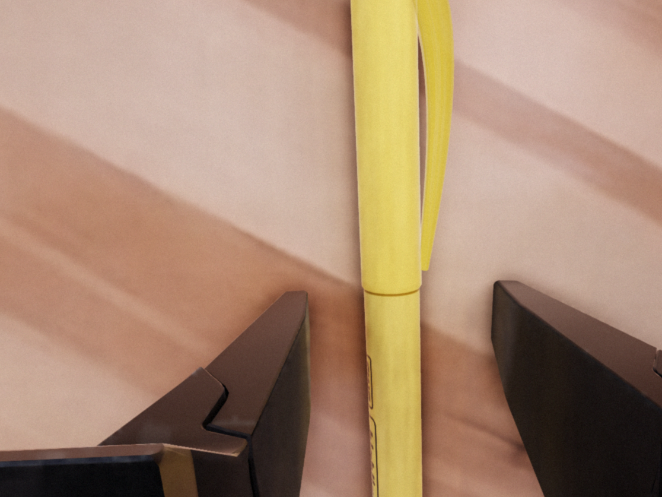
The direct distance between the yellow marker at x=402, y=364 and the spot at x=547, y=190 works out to 4.0 cm.
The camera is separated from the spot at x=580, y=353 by 8.0 cm.
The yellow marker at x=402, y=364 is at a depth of 10.5 cm.
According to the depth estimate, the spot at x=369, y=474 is 12.1 cm from the camera.
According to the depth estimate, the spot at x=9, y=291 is 11.7 cm from the camera.
